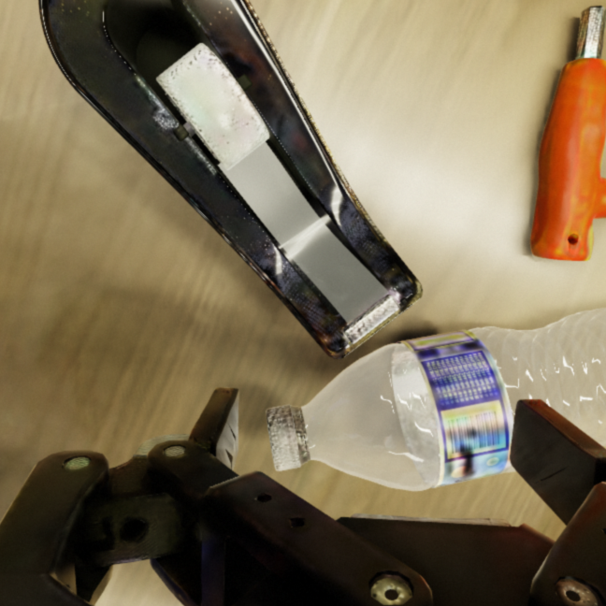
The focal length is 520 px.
Operator: The large orange hex key at <571, 231> is less than 11 centimeters from camera, true? True or false?
Robot: false
Operator: How distant is the spot at pixel <574, 455> from the black tape dispenser at <253, 151> in centimetres?
Robot: It's about 14.0 centimeters.
Operator: Do you think the spot at pixel <472, 349> or the black tape dispenser at <253, 151> is closer to the camera?
Robot: It looks like the black tape dispenser at <253, 151> is nearer.
